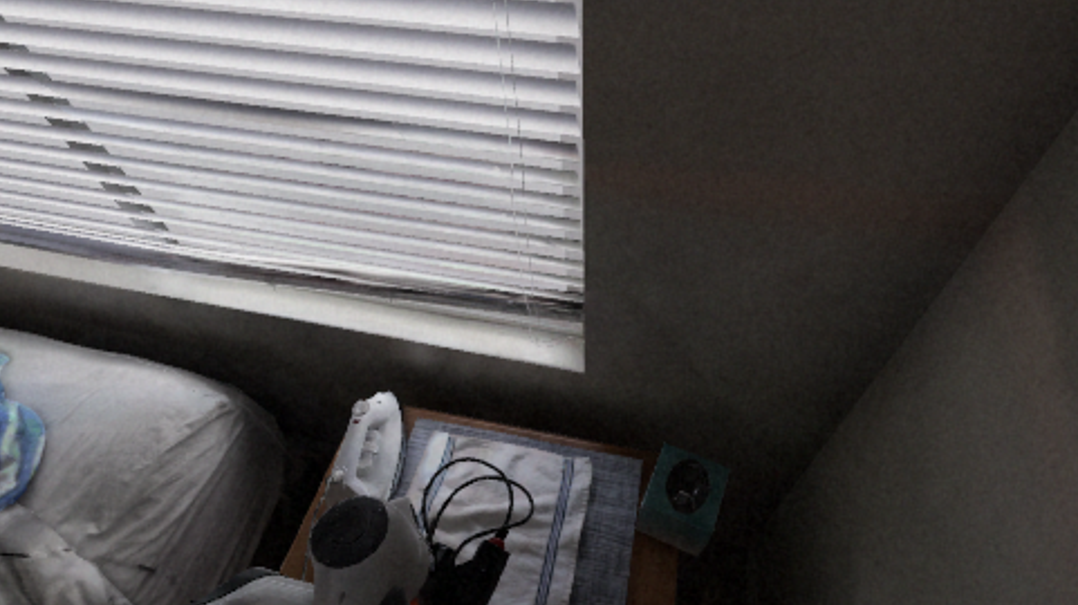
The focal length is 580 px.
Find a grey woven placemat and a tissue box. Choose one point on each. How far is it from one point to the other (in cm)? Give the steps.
Grey woven placemat: at (610, 565), depth ≈ 96.8 cm
Tissue box: at (695, 496), depth ≈ 91.7 cm
Offset across the image ≈ 18.7 cm
Depth offset = 96.8 − 91.7 = 5.1 cm
Total distance = √(offset across the image² + depth offset²) = √(18.7² + 5.1²) = 19.4 cm
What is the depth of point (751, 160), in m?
0.644
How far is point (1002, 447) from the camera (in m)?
0.557
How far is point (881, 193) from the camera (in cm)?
64.0
